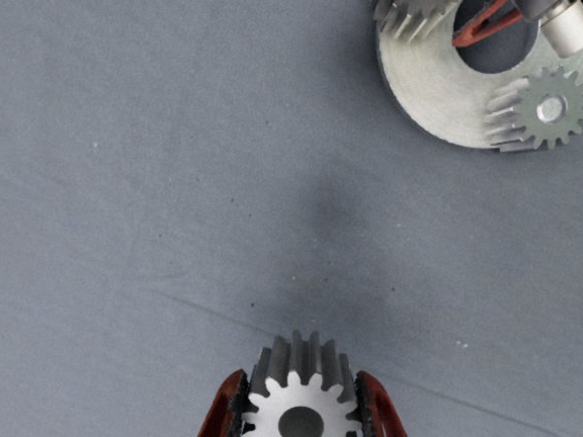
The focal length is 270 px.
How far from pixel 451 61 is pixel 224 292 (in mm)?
207

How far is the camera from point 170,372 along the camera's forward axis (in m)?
0.21

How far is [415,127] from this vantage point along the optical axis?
6.77 inches

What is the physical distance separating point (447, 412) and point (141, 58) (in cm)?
32.6

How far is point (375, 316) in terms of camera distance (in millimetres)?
193

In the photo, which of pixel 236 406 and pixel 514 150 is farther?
pixel 514 150

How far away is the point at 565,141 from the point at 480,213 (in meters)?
0.06

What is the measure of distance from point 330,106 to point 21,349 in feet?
0.91

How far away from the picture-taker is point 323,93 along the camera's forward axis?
0.17 m

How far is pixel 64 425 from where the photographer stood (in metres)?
0.22

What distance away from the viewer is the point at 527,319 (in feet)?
0.62

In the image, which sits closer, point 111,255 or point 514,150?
point 514,150

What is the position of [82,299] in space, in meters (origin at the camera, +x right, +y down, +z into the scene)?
(-0.146, 0.057, 0.200)

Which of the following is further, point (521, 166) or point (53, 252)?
point (53, 252)

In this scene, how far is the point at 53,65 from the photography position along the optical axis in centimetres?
17.7

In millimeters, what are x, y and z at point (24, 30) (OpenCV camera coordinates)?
(-161, -114, 174)

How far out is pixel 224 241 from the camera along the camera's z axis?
0.620 ft

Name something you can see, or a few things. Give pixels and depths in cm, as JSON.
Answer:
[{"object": "planetary gear", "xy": [520, 116], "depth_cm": 13.8}]
